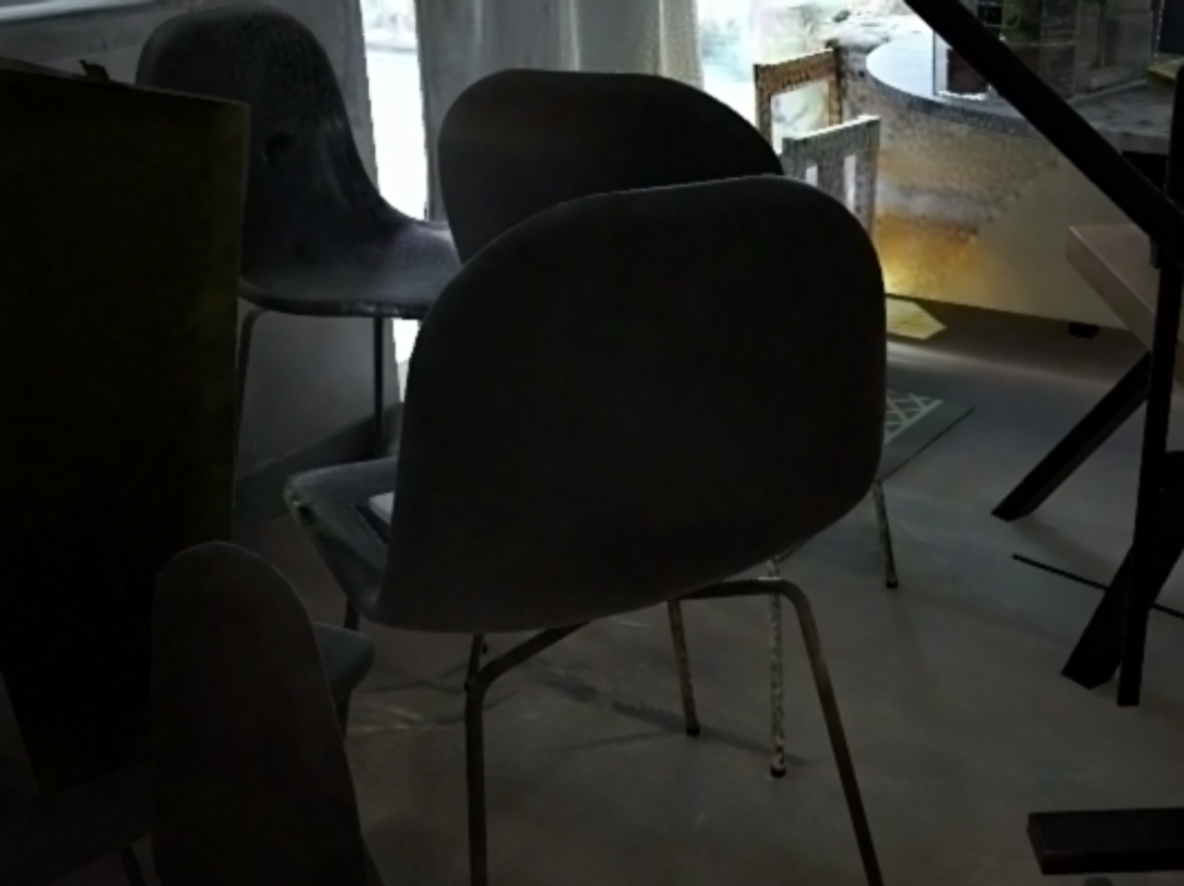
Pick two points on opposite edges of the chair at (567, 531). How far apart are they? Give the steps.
Actual size ≈ 45.6 cm
Endpoints: (304, 531), (821, 531)
Size in pixels = 821 − 304 = 517 px
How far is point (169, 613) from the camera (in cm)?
84.9
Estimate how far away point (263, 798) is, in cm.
86.1
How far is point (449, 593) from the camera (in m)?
1.172
